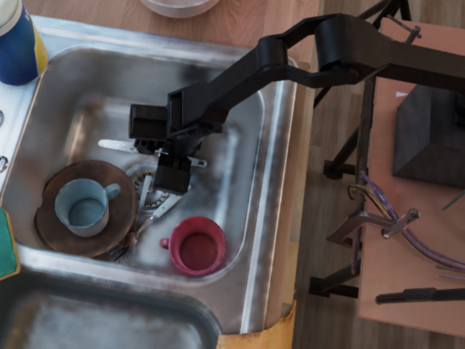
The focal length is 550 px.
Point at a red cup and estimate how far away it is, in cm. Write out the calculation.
Pixel: (209, 246)
Edges: (178, 223), (216, 267)
Span in the image = √((216 − 178)² + (267 − 223)²) = 58 px
Actual span ≈ 10.0 cm
Distance = focal length × actual span / span in the image = 550 × 10.0 / 58 = 94.8 cm
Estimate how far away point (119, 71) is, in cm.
103.6
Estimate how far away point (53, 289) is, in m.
0.98
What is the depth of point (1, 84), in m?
0.95
